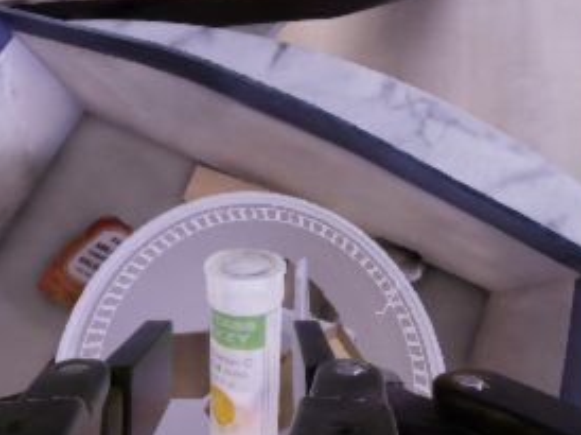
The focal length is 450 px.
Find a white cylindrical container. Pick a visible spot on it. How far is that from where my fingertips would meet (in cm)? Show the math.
Where the fingertips would meet: at (232, 359), depth ≈ 12.3 cm
White cylindrical container: at (244, 351), depth ≈ 17.3 cm
Ahead = object depth - fingertip depth = 17.3 - 12.3 = 5.0 cm
Right of the fingertips ≈ 0.1 cm
Down from the fingertips ≈ 1.9 cm
Straight-line distance = sqrt(ahead^2 + right^2 + down^2) = sqrt(5.0^2 + 0.1^2 + 1.9^2) = 5.3 cm
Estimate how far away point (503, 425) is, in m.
0.062
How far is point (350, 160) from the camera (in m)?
0.218
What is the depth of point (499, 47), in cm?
117.8
